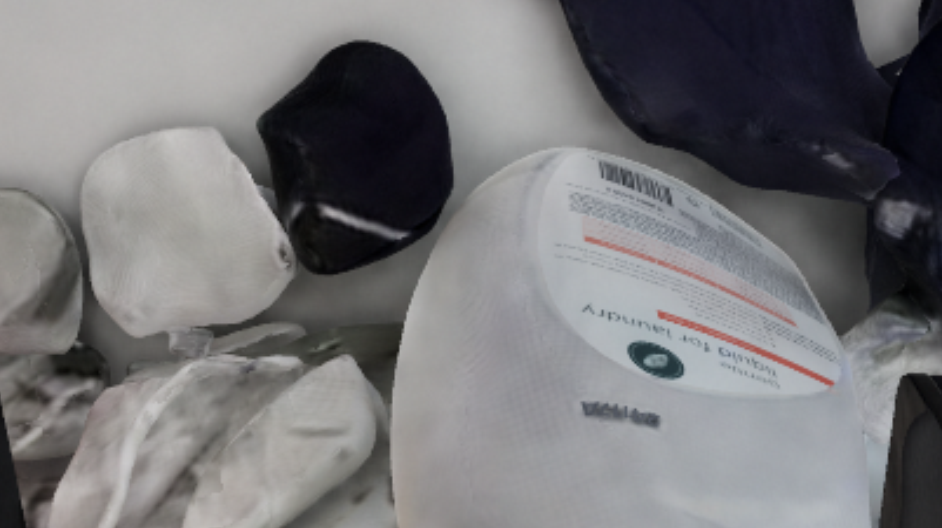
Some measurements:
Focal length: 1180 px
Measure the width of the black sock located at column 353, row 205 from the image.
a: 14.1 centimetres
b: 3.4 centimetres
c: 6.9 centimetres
c
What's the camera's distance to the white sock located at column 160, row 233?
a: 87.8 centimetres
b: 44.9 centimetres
b
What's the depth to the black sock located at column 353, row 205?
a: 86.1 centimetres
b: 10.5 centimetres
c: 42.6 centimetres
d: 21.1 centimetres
c
